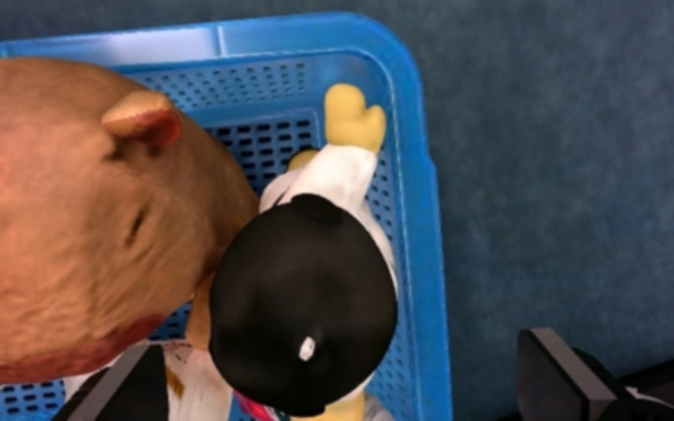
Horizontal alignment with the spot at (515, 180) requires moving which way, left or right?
right
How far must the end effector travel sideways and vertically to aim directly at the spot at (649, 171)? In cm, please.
right by 20.4 cm, up by 1.9 cm
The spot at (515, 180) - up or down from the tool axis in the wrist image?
up
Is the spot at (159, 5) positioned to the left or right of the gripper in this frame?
left
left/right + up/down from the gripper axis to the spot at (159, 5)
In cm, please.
left by 10.3 cm, up by 11.8 cm
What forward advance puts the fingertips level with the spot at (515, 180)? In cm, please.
23.9 cm
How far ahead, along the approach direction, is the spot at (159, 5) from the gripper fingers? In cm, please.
22.1 cm
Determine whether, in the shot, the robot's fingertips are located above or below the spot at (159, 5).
below
